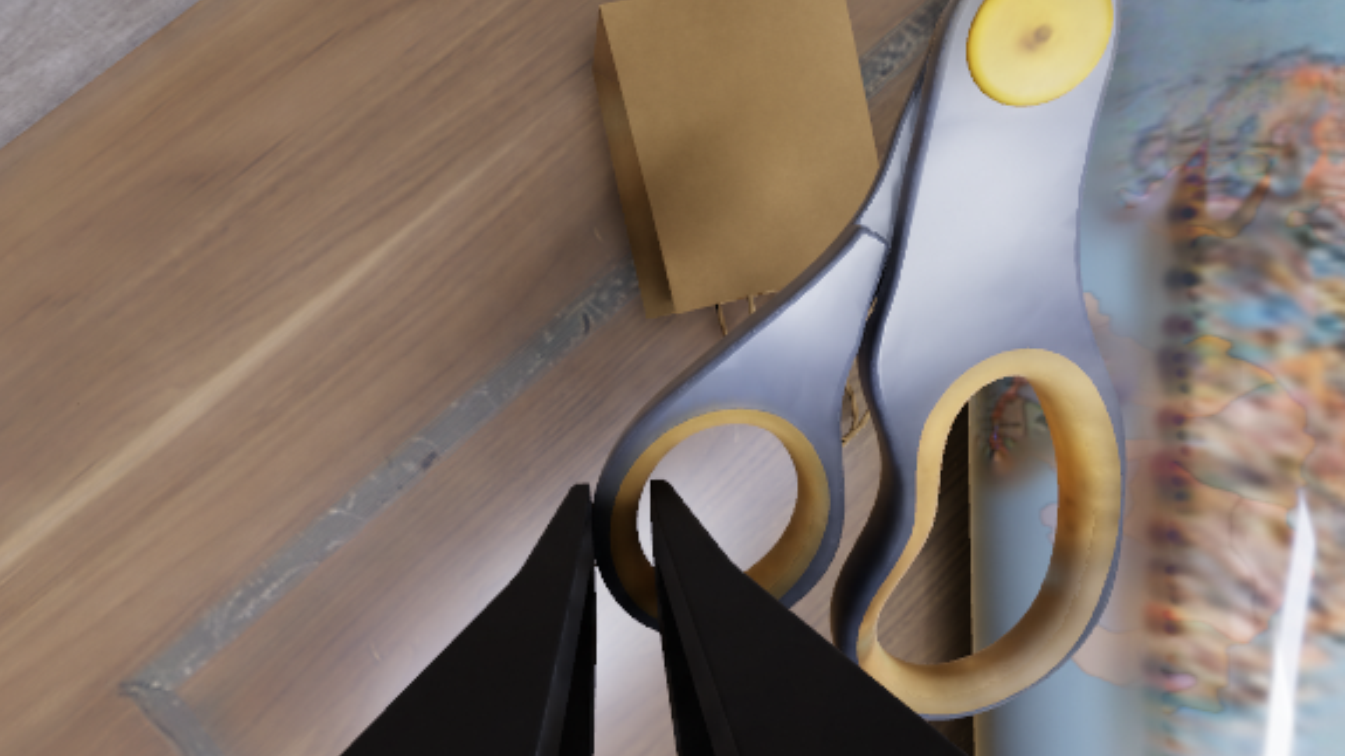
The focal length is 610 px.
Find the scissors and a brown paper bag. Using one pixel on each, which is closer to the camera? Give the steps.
Scissors: pixel (950, 202), depth ≈ 8.1 cm
Brown paper bag: pixel (721, 85), depth ≈ 28.6 cm
Depths: 8.1 < 28.6
Answer: scissors
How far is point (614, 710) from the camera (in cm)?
32.6
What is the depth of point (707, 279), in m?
0.288
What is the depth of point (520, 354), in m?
0.333
